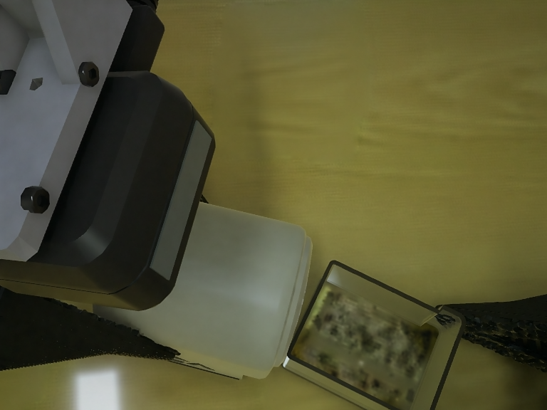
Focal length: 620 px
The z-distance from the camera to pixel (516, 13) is 32.4cm.
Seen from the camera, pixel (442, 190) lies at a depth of 28.5cm.
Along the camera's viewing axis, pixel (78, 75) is 10.4cm out.
